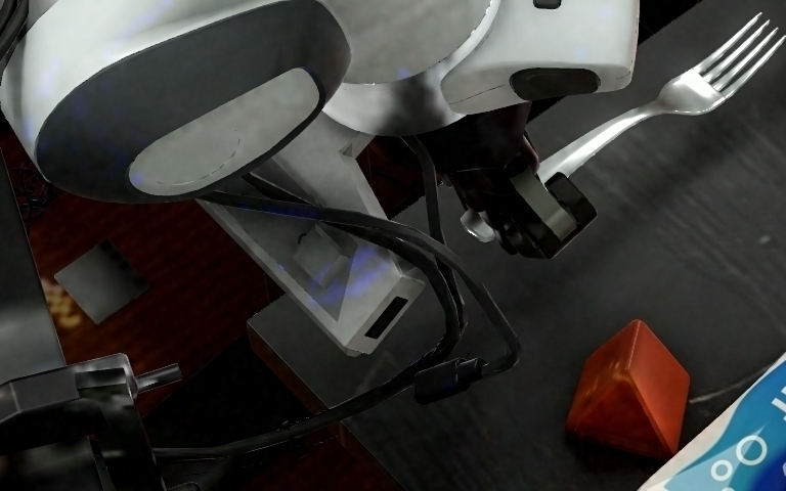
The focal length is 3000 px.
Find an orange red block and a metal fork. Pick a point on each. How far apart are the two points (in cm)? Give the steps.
Orange red block: pixel (617, 397), depth ≈ 124.2 cm
Metal fork: pixel (694, 97), depth ≈ 131.5 cm
Offset across the image ≈ 13.3 cm
Depth offset = 131.5 - 124.2 = 7.3 cm
Total distance = sqrt(offset across the image^2 + depth offset^2) = sqrt(13.3^2 + 7.3^2) = 15.2 cm
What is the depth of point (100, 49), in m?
0.967
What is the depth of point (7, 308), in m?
1.075
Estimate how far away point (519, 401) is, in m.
1.270
